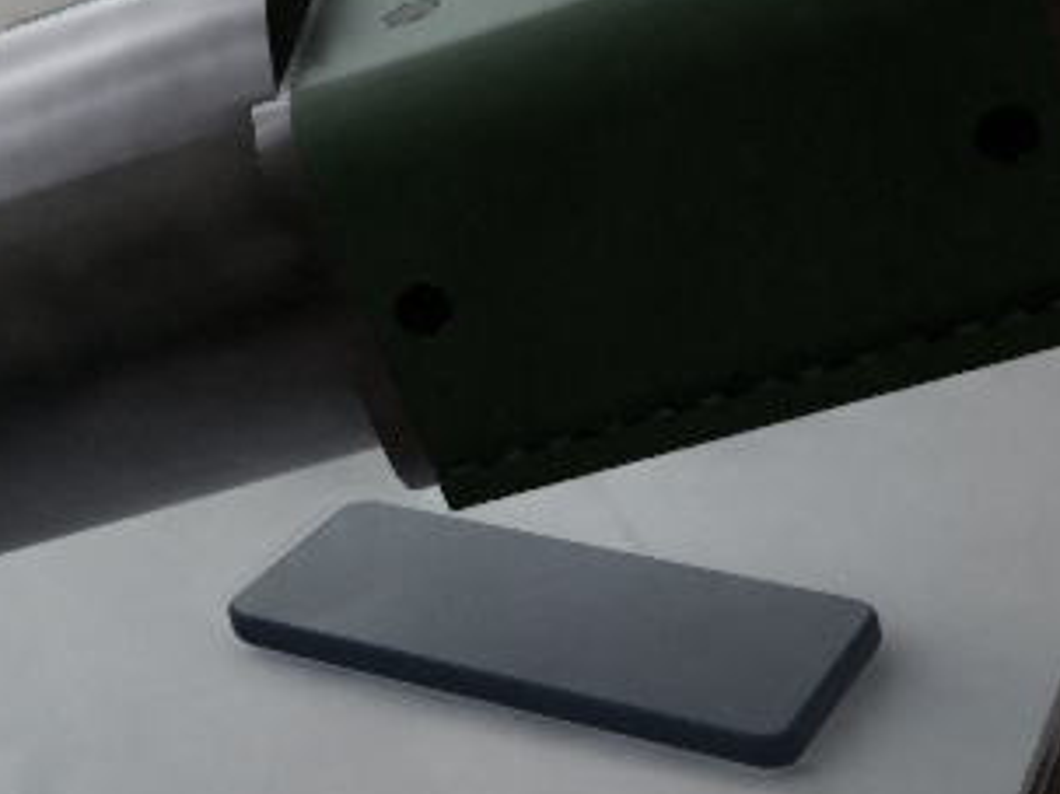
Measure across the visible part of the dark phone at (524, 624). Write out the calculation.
Actual size ≈ 17.2 cm
Edges: (266, 572), (845, 690)
Size in the image = √((845 - 266)² + (690 - 572)²) = 591 px
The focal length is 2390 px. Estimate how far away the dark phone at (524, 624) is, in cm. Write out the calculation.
Distance from the camera = focal length × actual size / size in the image = 2390 × 17.2 / 591 = 69.6 cm
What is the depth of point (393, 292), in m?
0.276
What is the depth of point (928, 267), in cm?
26.7
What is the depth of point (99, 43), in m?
0.287
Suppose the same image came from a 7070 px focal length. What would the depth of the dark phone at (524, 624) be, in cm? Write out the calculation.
Distance from the camera = focal length × actual size / size in the image = 7070 × 17.2 / 591 = 205.8 cm
